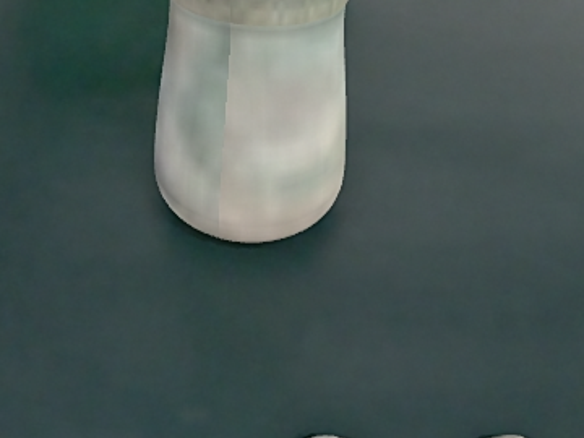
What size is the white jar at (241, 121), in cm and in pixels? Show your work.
Real size ≈ 5.6 cm
Edges: (157, 117), (345, 126)
Size in pixels = √((345 − 157)² + (126 − 117)²) = 188 px
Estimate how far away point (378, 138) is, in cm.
22.5
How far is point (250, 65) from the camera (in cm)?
13.7
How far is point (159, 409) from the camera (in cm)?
15.4
